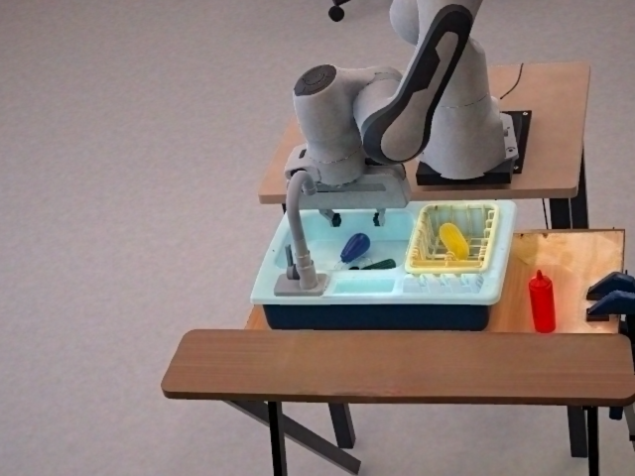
(1) How far from the camera would you say the grey faucet spout located at x=300, y=274 is? Measure in m. Tell me briefly.
Solution: Depth: 1.91m.
(2) The surface at x=334, y=314 is how far from the camera? Measure in m. Tell me briefly.
Solution: I'd estimate 1.94m.
(3) What's the range from the camera to the surface at x=236, y=361? Measure in m. Tell me briefly.
Solution: Its depth is about 1.81m.
(4) how far is it the red squeeze bottle located at x=540, y=305 to the yellow corn located at x=456, y=245
Measure in m. Tell me briefly.
Solution: I'd say 0.20m.
(5) How far back from the lens is the yellow corn located at x=456, y=245? Measure in m. Tell me briefly.
Solution: Roughly 1.99m from the viewpoint.
